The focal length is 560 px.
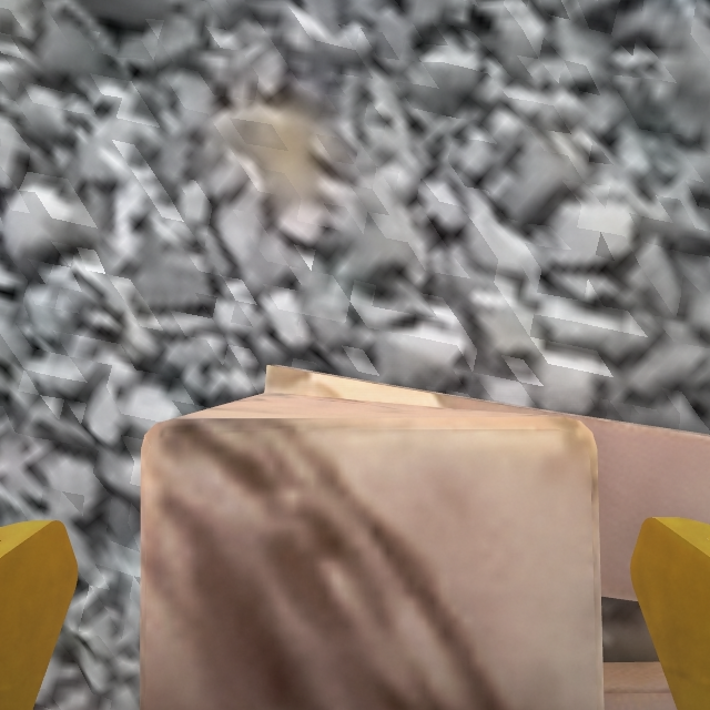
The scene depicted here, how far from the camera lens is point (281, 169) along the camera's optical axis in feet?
0.577

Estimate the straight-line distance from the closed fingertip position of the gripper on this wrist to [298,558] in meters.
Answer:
0.039

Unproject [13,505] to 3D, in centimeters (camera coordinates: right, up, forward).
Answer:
(-10.9, -4.8, 18.0)

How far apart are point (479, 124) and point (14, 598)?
167 mm

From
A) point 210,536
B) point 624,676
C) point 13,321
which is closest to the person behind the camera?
point 210,536

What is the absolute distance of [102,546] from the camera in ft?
0.597

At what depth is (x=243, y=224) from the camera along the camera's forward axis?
0.176 metres

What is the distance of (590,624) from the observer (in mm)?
54

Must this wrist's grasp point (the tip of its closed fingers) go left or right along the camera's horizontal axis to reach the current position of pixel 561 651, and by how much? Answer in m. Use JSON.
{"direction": "right", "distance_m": 0.021}

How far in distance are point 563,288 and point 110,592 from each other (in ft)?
0.561

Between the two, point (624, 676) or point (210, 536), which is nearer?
point (210, 536)

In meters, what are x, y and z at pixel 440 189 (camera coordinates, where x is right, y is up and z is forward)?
(0.027, 0.051, 0.174)

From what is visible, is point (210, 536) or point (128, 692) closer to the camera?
point (210, 536)

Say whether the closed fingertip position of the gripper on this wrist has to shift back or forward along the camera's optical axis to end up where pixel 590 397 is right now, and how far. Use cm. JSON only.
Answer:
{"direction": "forward", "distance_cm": 7.8}

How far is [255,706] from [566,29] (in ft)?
0.632

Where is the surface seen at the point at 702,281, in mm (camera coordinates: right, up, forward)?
(105, 22, 170)

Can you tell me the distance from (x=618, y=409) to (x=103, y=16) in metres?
0.206

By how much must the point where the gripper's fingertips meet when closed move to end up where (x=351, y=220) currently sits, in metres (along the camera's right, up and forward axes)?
(0.000, 0.073, 0.081)

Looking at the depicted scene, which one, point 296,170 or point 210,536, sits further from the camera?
point 296,170

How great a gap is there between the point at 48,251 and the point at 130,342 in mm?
41

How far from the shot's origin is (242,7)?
18.0 cm

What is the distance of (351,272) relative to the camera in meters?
0.177

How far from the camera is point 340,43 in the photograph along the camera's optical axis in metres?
0.175

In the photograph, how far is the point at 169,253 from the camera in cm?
17.8

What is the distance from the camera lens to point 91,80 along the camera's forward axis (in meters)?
0.182

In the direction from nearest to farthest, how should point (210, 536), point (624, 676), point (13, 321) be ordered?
point (210, 536)
point (624, 676)
point (13, 321)

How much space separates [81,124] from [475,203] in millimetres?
128
